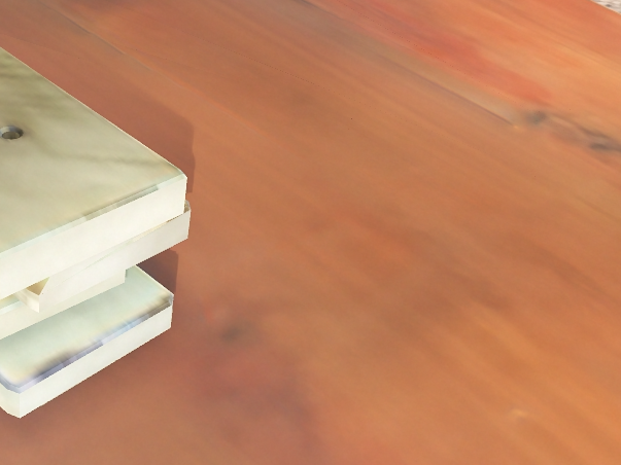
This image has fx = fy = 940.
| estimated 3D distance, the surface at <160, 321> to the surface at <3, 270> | 5.1 cm. |
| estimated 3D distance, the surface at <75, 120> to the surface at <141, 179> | 2.8 cm. |
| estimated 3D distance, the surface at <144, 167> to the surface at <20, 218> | 3.3 cm. |
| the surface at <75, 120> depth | 22.3 cm. |
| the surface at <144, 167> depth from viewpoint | 21.2 cm. |
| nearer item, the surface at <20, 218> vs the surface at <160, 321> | The surface at <20, 218>. |
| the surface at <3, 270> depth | 18.3 cm. |
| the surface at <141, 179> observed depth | 20.8 cm. |
